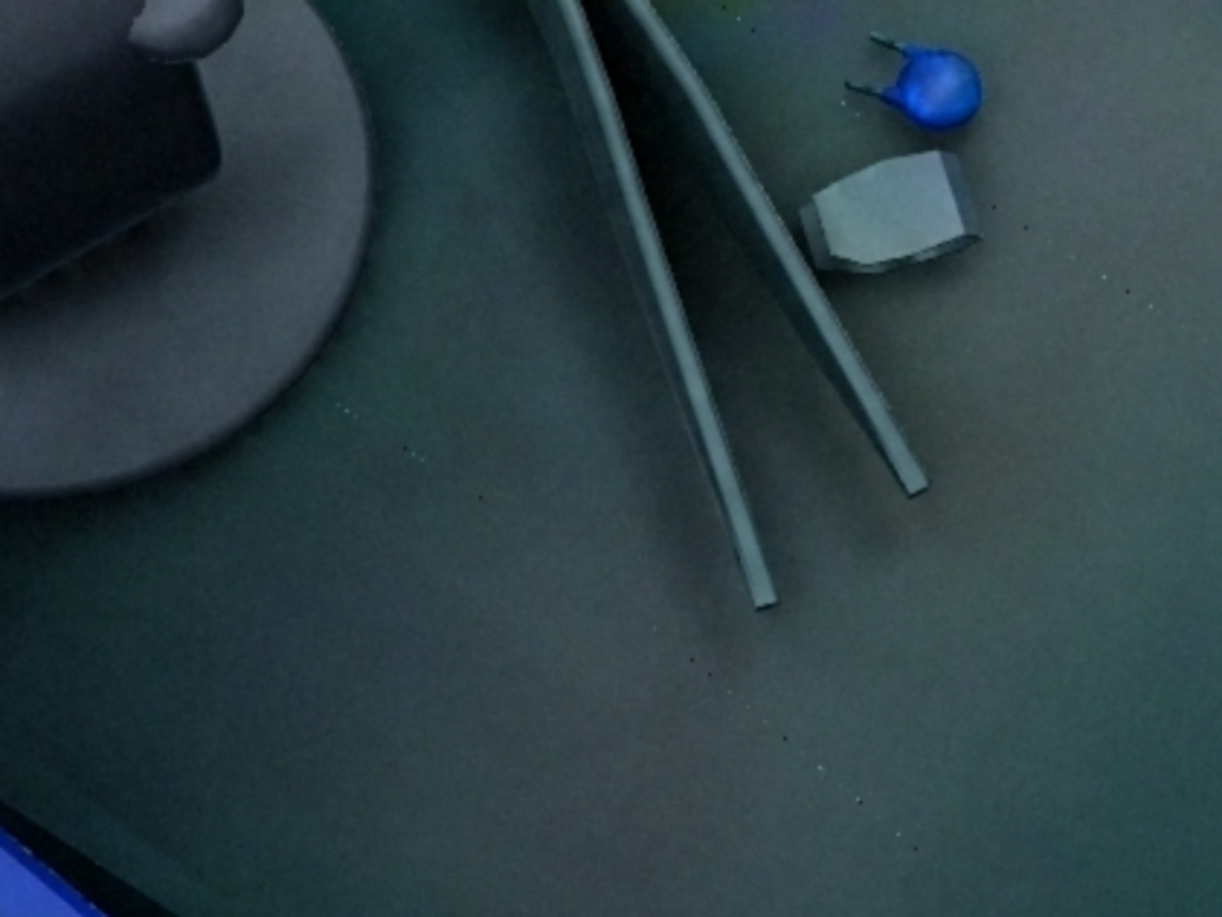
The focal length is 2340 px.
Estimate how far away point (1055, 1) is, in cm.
20.9
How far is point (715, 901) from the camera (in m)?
0.18
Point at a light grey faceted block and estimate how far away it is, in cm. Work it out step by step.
Pixel: (909, 219)
Edge pixels: (807, 240), (969, 191)
Size in the image = sqrt((969 - 807)**2 + (240 - 191)**2) = 169 px
Actual size ~ 1.4 cm
Distance = focal length * actual size / size in the image = 2340 * 1.4 / 169 = 19.4 cm
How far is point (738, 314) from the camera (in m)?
0.20
